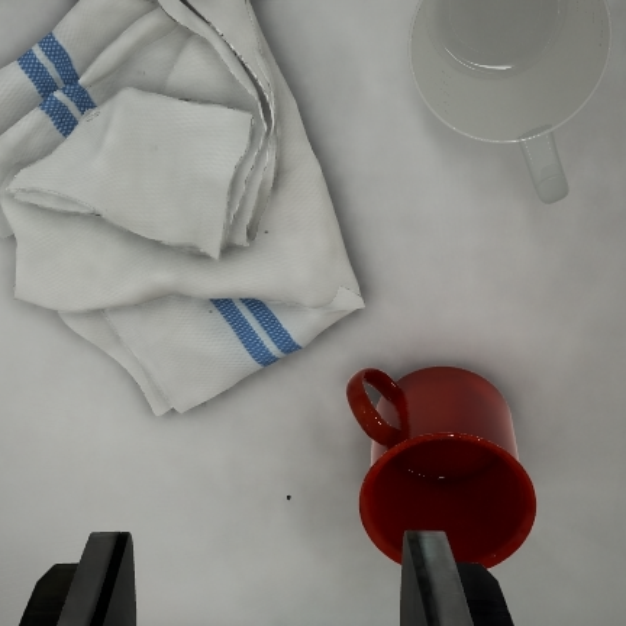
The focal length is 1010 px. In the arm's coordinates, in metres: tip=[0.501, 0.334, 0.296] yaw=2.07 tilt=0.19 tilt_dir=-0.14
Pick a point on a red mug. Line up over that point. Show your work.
Red mug: at (480, 474)
Going straight down, the gripper lands at: (366, 74)
Error right in the image ≈ 0.074 m
Error up in the image ≈ -0.233 m
Image right, in the arm's axes = (cos(yaw), sin(yaw)) = (cos(2.07), sin(2.07)) = (-0.479, 0.878)
Image up, in the arm's axes = (-sin(yaw), cos(yaw)) = (-0.878, -0.479)
Move = error right × image right + error up × image up = 0.074 × (-0.479, 0.878) + (-0.233) × (-0.878, -0.479) = (0.169, 0.177) m
New position = tip + move = (0.501, 0.334) + (0.169, 0.177) = (0.670, 0.511) m
Length of the move = √(0.169² + 0.177²) = 0.245 m
Lined up before moving (within 0.02 m)? 0.245 ≥ 0.02, so no
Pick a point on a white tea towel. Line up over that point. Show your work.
White tea towel: at (157, 207)
Going straight down, the gripper lands at: (366, 74)
Error right in the image ≈ -0.104 m
Error up in the image ≈ -0.063 m
Image right, in the arm's axes = (cos(yaw), sin(yaw)) = (cos(2.07), sin(2.07)) = (-0.479, 0.878)
Image up, in the arm's axes = (-sin(yaw), cos(yaw)) = (-0.878, -0.479)
Move = error right × image right + error up × image up = -0.104 × (-0.479, 0.878) + (-0.063) × (-0.878, -0.479) = (0.105, -0.061) m
New position = tip + move = (0.501, 0.334) + (0.105, -0.061) = (0.606, 0.273) m
Length of the move = √(0.105² + (-0.061)²) = 0.121 m
Lined up before moving (within 0.02 m)? 0.121 ≥ 0.02, so no
